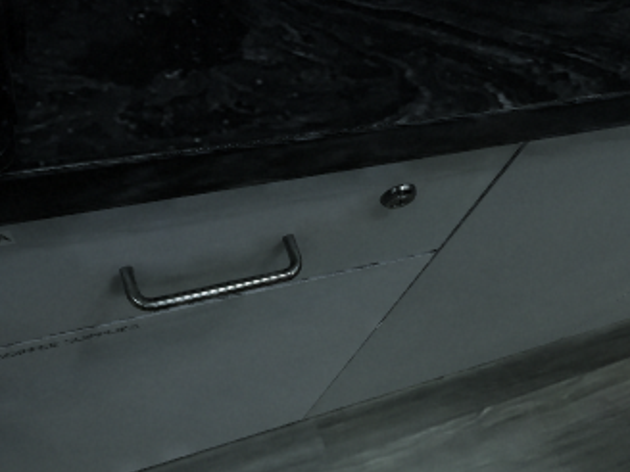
Identify the one closer to the camera: pixel <260, 449> or pixel <70, 375>. pixel <70, 375>
From the camera, how far is pixel <513, 336>? approx. 105.0 cm
Of the two, pixel <104, 77> and pixel <348, 223>, which one is farther back? pixel <348, 223>
camera to pixel <565, 116> distance pls approx. 42.3 cm
Range to pixel <206, 185>? approx. 36.4 cm
